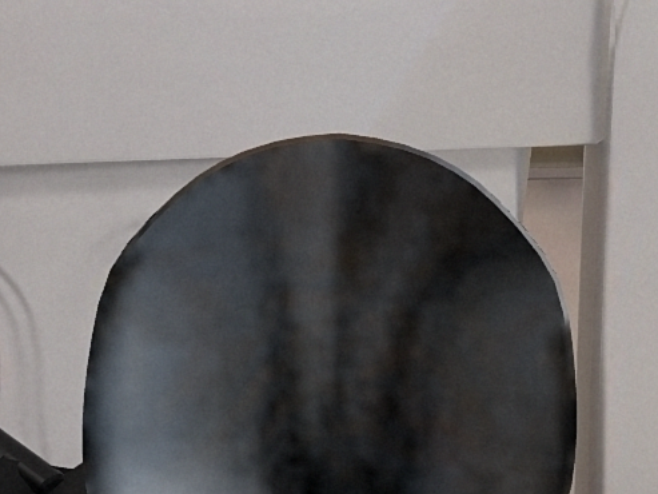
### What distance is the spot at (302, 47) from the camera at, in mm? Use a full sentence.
Looking through the camera, the spot at (302, 47) is about 293 millimeters away.

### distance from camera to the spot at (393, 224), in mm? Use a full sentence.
The depth of the spot at (393, 224) is 76 millimeters.

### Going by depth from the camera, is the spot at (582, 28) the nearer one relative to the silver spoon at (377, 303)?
No

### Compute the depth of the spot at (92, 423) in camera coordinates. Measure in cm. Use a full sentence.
The z-distance from the camera to the spot at (92, 423) is 8.0 centimeters.

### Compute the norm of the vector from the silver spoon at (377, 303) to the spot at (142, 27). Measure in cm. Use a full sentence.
The distance of the silver spoon at (377, 303) from the spot at (142, 27) is about 22.5 centimeters.

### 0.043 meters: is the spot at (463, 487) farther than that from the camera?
Yes

